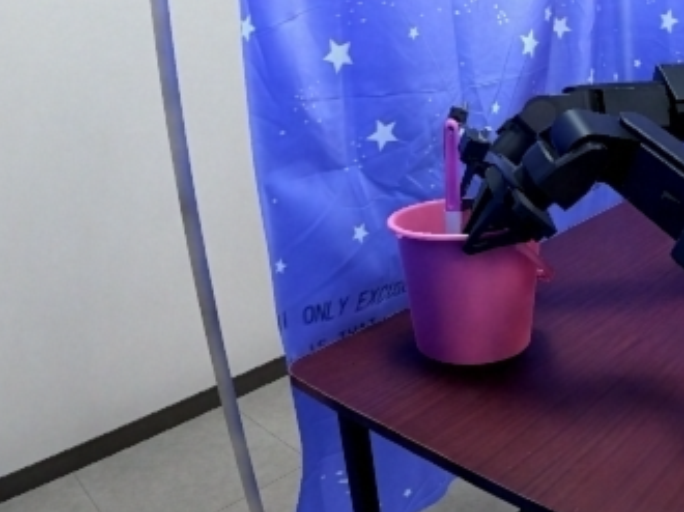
How far away from the viewer does the pink bucket seen at (438, 274) sit? 30.9 inches
How far away from the viewer does the point at (631, 237) sit? 48.4 inches
How far away from the viewer does the point at (83, 86) sit? 69.1 inches
How far away from the viewer does the point at (575, 280) sit? 42.0 inches
